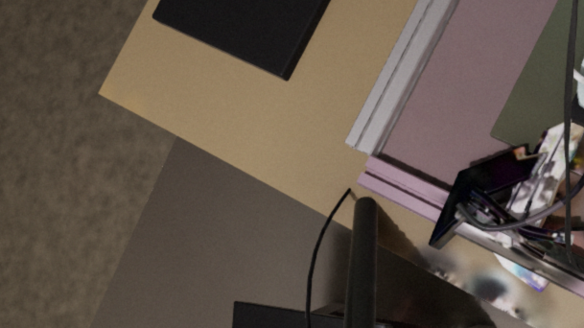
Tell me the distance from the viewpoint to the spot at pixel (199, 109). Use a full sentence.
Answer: The estimated depth of the spot at pixel (199, 109) from the camera is 98.8 cm.
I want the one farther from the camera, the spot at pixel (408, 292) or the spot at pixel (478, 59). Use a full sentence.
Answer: From the camera's viewpoint, the farther of the spot at pixel (408, 292) and the spot at pixel (478, 59) is the spot at pixel (408, 292).
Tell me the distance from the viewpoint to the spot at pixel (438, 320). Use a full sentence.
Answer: From the lens, the spot at pixel (438, 320) is about 154.1 cm away.
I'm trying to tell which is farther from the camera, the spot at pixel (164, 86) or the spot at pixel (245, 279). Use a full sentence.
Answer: Between the spot at pixel (245, 279) and the spot at pixel (164, 86), the one that lies farther from the camera is the spot at pixel (245, 279).
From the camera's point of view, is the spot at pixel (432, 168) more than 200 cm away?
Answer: No
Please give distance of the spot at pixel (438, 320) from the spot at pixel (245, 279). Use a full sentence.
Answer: The spot at pixel (438, 320) and the spot at pixel (245, 279) are 49.4 cm apart.
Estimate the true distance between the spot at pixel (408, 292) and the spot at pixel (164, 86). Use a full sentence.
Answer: A string stretched from the spot at pixel (408, 292) to the spot at pixel (164, 86) would measure 82.9 cm.
